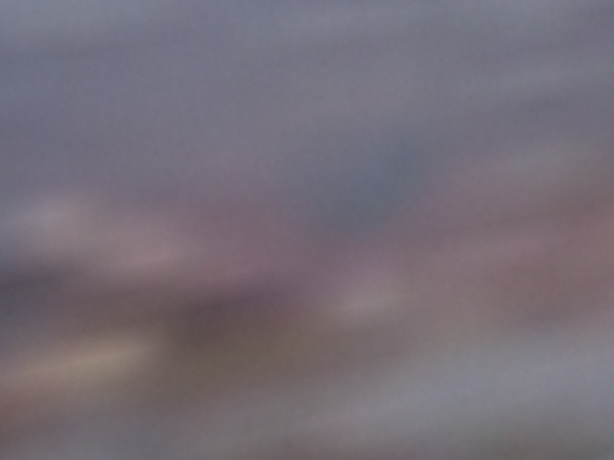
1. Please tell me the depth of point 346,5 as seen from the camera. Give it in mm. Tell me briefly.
It's about 478 mm away.
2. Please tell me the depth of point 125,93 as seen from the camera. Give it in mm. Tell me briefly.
It's 455 mm away.
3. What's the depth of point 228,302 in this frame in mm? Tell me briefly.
Somewhere near 482 mm.
